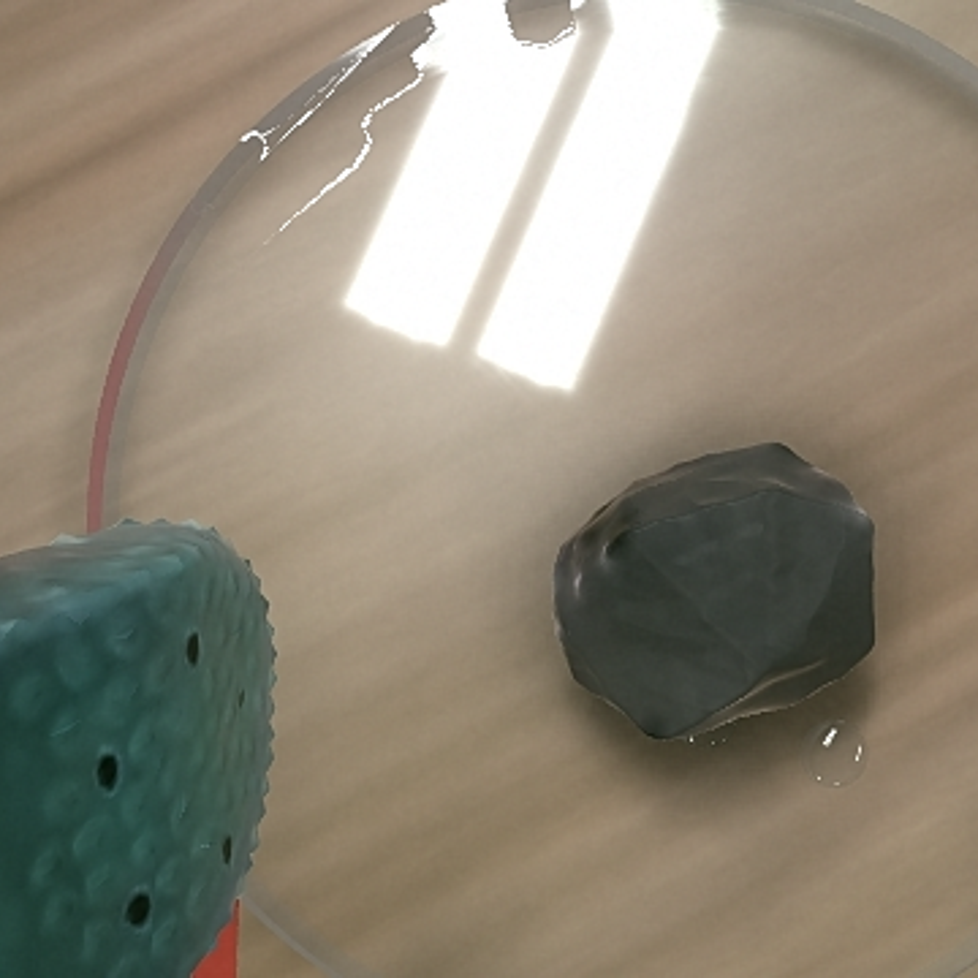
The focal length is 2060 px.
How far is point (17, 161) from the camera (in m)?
0.18
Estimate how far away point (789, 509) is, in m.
0.16
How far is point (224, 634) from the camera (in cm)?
10.7
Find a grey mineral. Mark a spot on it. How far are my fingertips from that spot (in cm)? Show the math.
Where the fingertips would meet: pixel (673, 643), depth ≈ 11.9 cm
Grey mineral: pixel (762, 612), depth ≈ 15.6 cm
Forward = object depth - fingertip depth = 15.6 - 11.9 = 3.7 cm
Right of the fingertips ≈ 0.5 cm
Down from the fingertips ≈ 0.0 cm
Total distance = √(forward² + right² + down²) = √(3.7² + 0.5² + 0.0²) = 3.7 cm
